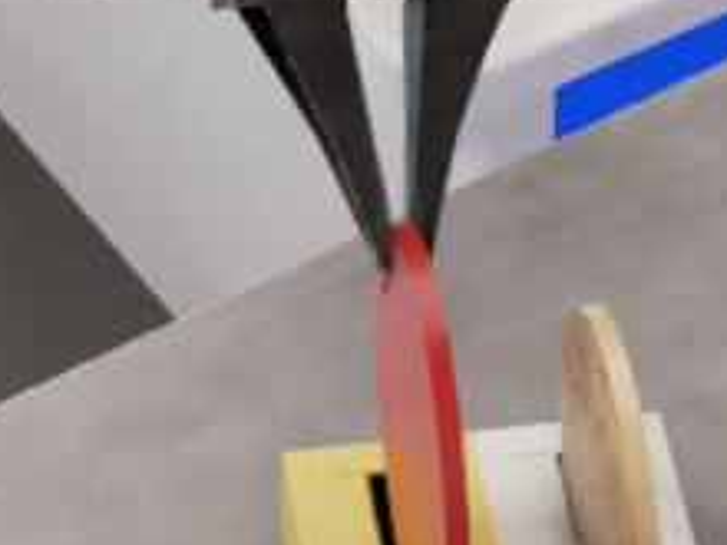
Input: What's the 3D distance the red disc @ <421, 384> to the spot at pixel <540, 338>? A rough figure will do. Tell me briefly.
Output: It's about 0.2 m.
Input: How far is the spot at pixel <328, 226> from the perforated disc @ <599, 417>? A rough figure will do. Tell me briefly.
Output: About 0.8 m apart.
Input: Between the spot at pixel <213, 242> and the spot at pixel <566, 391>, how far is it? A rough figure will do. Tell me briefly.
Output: They're about 0.9 m apart.
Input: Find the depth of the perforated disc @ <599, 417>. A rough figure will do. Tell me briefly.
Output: That's 1.5 m.
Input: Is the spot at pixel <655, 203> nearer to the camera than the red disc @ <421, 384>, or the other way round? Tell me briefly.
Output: The red disc @ <421, 384> is in front.
